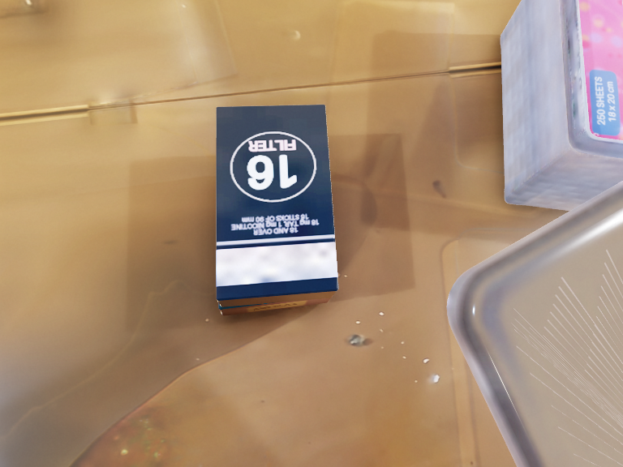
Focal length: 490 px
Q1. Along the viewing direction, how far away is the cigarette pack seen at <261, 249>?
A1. 224 mm, roughly.

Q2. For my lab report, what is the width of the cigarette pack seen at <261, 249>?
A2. Maybe 55 mm.

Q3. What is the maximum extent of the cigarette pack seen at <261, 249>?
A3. 97 mm, roughly.

